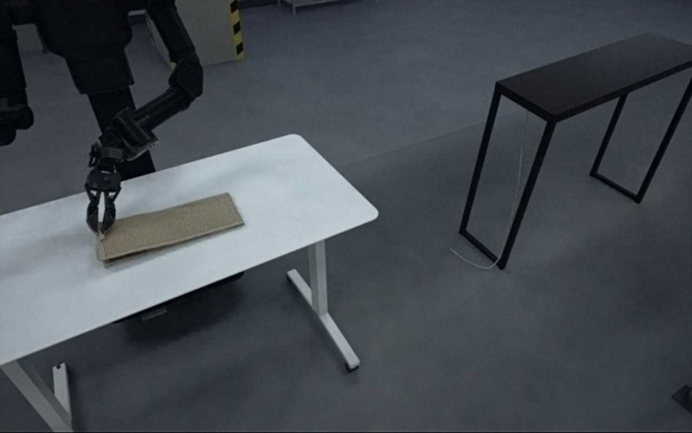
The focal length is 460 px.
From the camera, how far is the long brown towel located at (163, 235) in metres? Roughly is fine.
1.3 m.

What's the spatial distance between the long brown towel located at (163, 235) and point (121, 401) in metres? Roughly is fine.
0.9 m.

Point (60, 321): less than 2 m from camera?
Yes.

